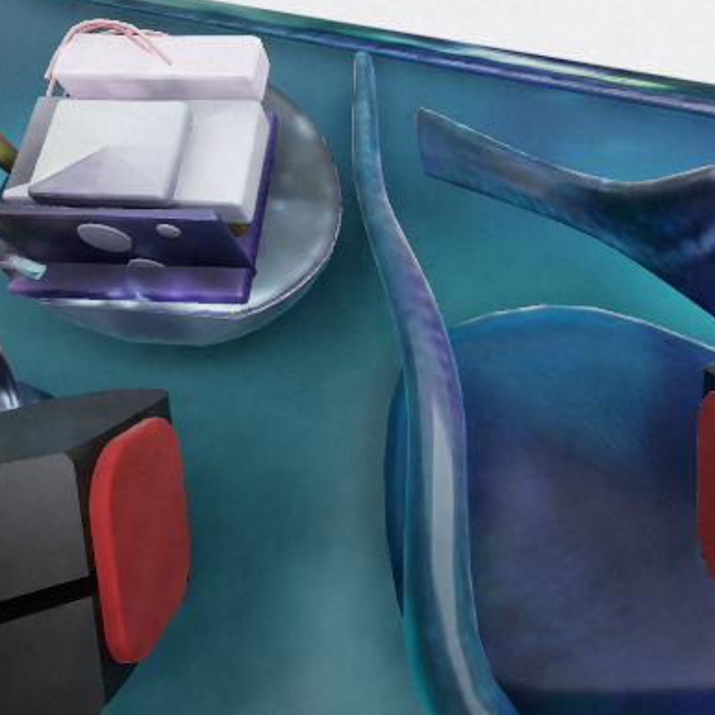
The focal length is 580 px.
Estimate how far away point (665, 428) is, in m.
0.147
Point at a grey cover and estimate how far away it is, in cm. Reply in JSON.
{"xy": [193, 238], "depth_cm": 13.4}
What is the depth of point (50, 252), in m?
0.145
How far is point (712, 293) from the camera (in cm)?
14.0
